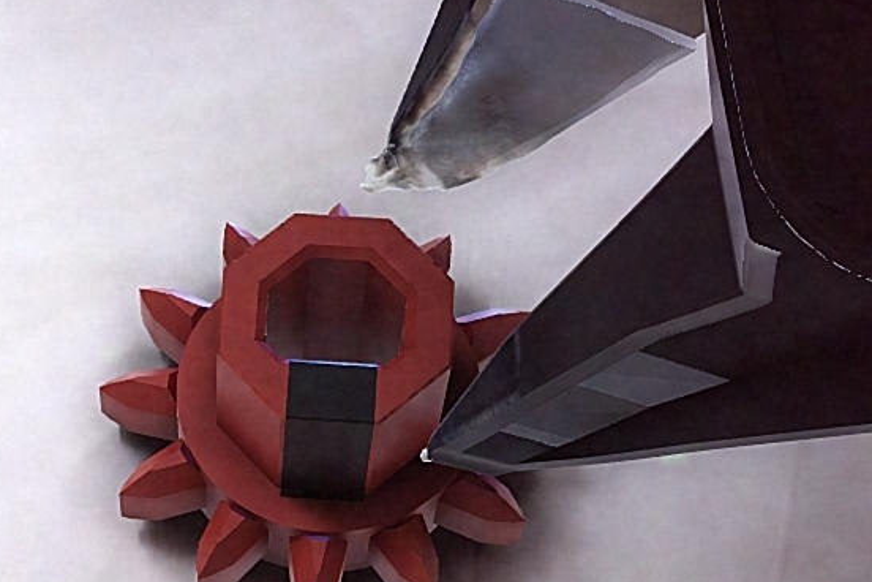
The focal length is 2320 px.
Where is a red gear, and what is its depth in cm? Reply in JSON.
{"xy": [375, 372], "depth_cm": 23.7}
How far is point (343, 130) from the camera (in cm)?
28.3
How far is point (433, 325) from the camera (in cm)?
23.9
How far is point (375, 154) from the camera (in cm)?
28.2
